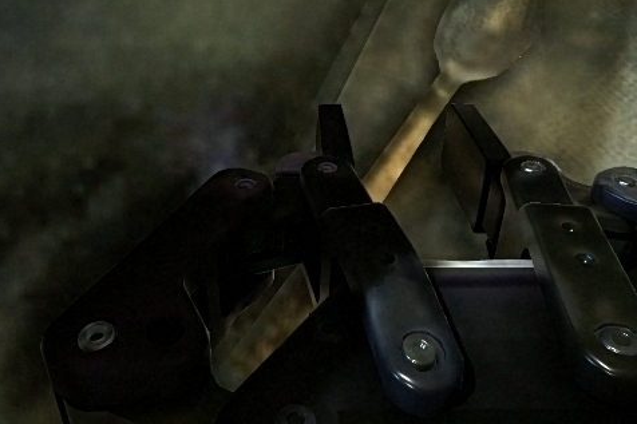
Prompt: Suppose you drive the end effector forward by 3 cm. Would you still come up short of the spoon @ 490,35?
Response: yes

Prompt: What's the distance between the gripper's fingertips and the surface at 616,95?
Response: 8.0 cm

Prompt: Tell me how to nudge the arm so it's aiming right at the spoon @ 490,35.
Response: 4.0 cm right, then 1.8 cm up

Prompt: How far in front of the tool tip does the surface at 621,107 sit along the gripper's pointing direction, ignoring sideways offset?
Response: 1.6 cm

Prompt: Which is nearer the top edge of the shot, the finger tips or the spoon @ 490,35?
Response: the spoon @ 490,35

